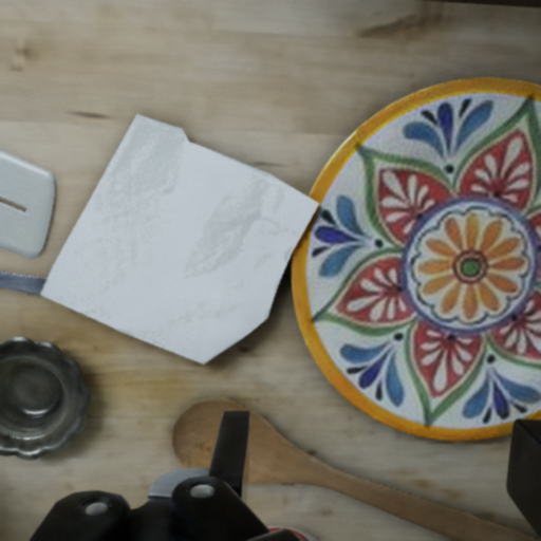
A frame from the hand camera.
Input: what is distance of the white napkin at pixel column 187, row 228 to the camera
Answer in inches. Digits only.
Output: 16.3
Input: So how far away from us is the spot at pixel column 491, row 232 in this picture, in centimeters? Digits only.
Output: 43.6
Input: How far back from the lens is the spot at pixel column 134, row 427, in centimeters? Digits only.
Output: 45.7
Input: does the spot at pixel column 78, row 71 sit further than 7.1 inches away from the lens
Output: Yes
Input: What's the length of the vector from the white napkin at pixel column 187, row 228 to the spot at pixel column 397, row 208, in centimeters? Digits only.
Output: 15.2
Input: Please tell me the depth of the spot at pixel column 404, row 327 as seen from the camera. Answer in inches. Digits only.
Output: 17.5
